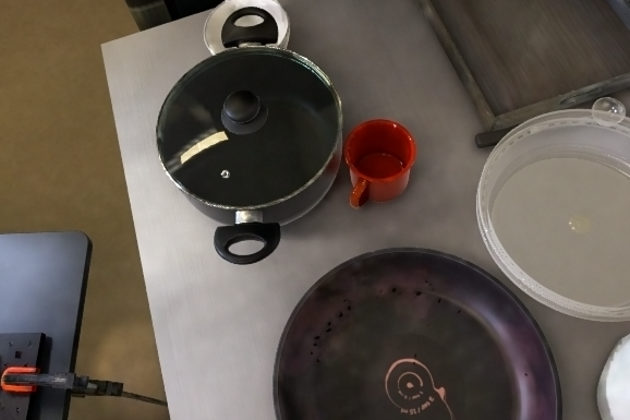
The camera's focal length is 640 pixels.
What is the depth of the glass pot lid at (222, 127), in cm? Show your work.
True size: about 24.6 cm
Edge pixels: (156, 127), (341, 127)
Size in the image = 341 - 156 = 185 px
Depth = focal length * true size / size in the image = 640 * 24.6 / 185 = 85.1 cm
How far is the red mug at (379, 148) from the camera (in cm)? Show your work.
True size: about 11.3 cm
Edge pixels: (376, 118), (386, 201)
Size in the image = sqrt((386 - 376)^2 + (201 - 118)^2) = 84 px
Depth = focal length * true size / size in the image = 640 * 11.3 / 84 = 86.1 cm
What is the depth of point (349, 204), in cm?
87.7
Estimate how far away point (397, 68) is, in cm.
97.3
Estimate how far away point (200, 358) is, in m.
0.806
